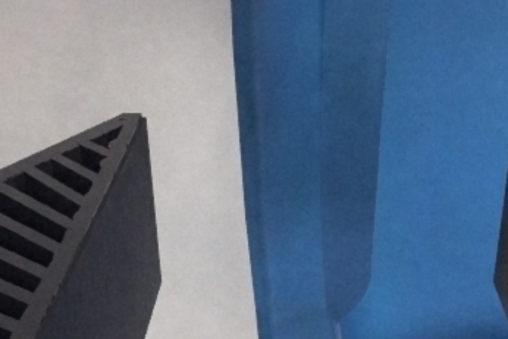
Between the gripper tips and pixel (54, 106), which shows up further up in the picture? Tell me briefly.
Pixel (54, 106) is further up in the picture.

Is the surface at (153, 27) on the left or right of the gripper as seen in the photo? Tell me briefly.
left

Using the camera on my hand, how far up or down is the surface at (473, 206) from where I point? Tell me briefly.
Around 60 millimetres down, I think.

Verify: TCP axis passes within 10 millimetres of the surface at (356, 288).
no

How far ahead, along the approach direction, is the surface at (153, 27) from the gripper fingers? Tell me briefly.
65 millimetres.

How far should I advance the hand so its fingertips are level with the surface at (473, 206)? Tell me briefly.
93 millimetres forward.

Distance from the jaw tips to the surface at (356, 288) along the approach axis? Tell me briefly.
Looks like 9 millimetres.

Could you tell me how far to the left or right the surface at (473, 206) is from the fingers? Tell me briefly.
Roughly 44 millimetres right.

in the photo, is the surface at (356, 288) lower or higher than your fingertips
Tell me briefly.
In the photo, the surface at (356, 288) appears lower than the fingertips.

